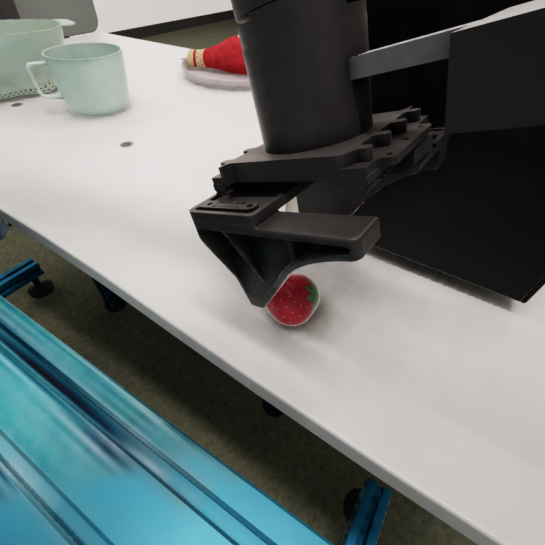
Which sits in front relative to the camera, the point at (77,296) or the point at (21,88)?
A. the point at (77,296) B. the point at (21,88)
B
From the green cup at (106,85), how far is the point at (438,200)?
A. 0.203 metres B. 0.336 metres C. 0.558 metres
C
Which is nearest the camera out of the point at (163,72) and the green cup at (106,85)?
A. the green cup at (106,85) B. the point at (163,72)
A
